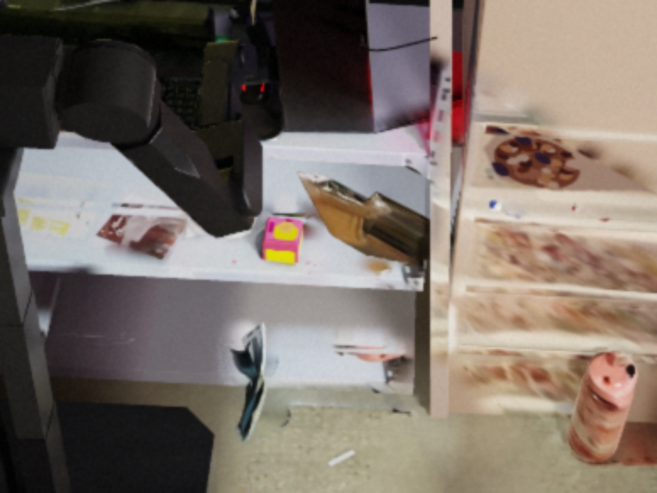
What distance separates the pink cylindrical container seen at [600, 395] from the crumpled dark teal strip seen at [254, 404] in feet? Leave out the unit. 2.4
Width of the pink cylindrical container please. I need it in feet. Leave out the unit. 0.4
